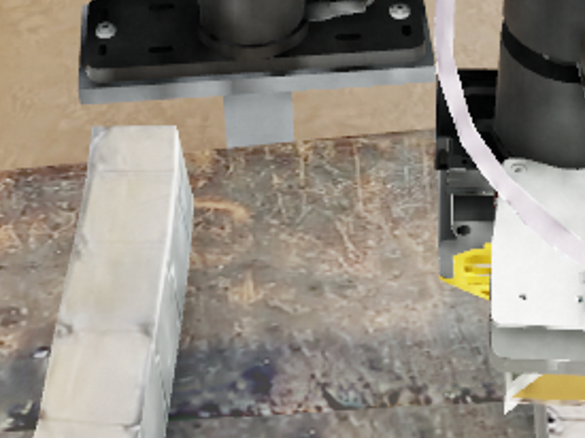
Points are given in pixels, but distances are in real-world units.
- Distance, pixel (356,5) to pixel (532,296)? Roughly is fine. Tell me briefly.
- About 40 cm, straight-line.
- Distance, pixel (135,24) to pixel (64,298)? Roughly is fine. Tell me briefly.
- About 26 cm, straight-line.
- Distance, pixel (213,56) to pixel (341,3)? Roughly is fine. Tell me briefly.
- About 8 cm, straight-line.
